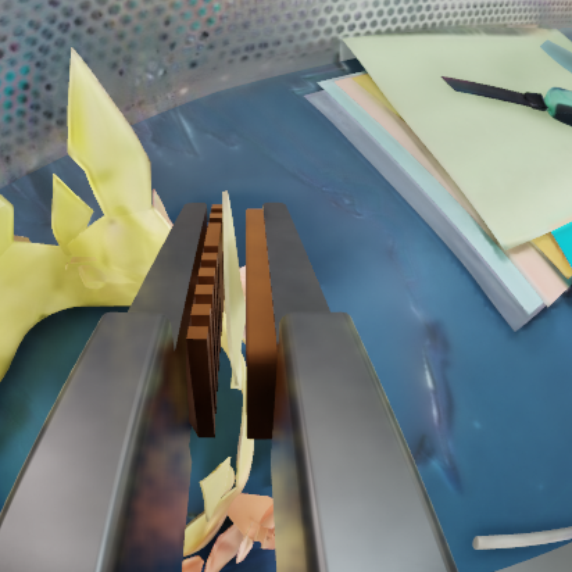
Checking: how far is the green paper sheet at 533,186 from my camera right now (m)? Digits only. 0.235
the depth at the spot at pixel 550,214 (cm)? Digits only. 22.5
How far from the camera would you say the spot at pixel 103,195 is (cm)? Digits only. 12.8
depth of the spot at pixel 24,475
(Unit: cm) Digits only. 2.0
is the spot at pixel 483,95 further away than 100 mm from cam Yes.
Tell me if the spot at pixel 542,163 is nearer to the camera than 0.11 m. No.
